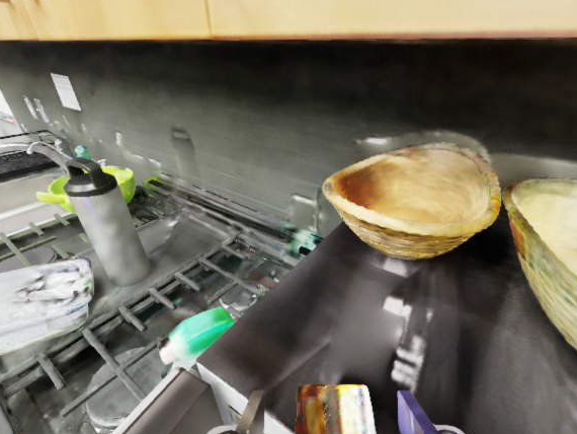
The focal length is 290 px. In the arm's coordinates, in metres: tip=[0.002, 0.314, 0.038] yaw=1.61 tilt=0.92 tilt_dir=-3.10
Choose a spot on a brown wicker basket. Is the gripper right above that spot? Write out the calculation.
Brown wicker basket: at (384, 194)
Going straight down, the gripper lands at: (329, 413)
Gap right in the picture ≈ 0.086 m
Gap up in the picture ≈ 0.264 m
Picture right, in the arm's axes = (cos(yaw), sin(yaw)) = (cos(1.61), sin(1.61)) = (-0.039, 0.999)
Picture up, in the arm's axes = (-sin(yaw), cos(yaw)) = (-0.999, -0.039)
Move = gap right · picture right + gap up · picture up = 0.086 · (-0.039, 0.999) + 0.264 · (-0.999, -0.039) = (-0.267, 0.076) m
Target = tip + move = (0.002, 0.314) + (-0.267, 0.076) = (-0.265, 0.390) m
Distance to move = √((-0.267)² + 0.076²) = 0.278 m
Lined up (within 0.02 m)? 0.278 ≥ 0.02, so no
